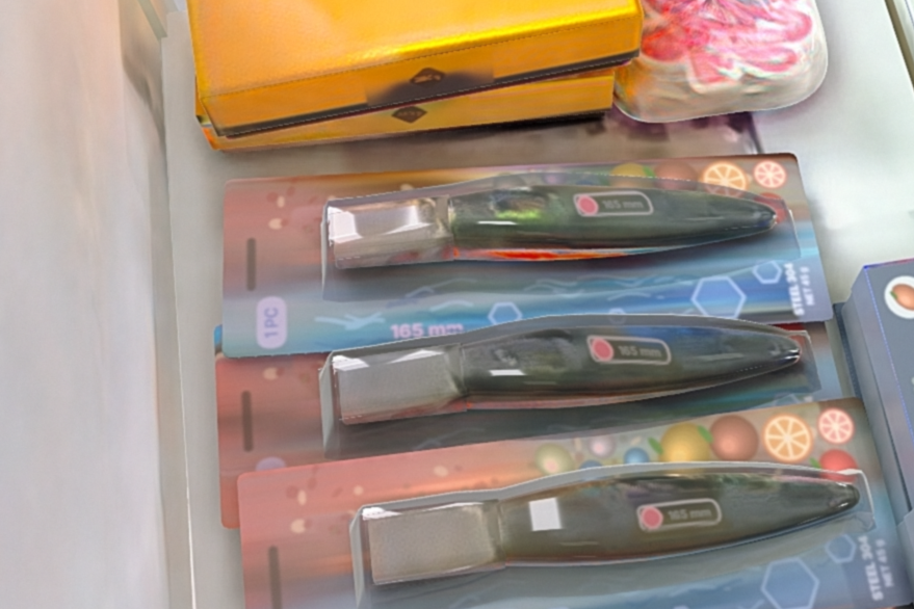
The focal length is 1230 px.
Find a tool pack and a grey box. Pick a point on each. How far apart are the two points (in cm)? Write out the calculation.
Tool pack: at (329, 394), depth ≈ 41.0 cm
Grey box: at (872, 394), depth ≈ 42.5 cm
Difference in the image plane ≈ 18.6 cm
Depth difference = 42.5 - 41.0 = 1.5 cm
Distance = √(difference in the image plane² + depth difference²) = √(18.6² + 1.5²) = 18.7 cm
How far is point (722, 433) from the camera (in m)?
0.426
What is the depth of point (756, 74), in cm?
48.9
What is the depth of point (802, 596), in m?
0.407
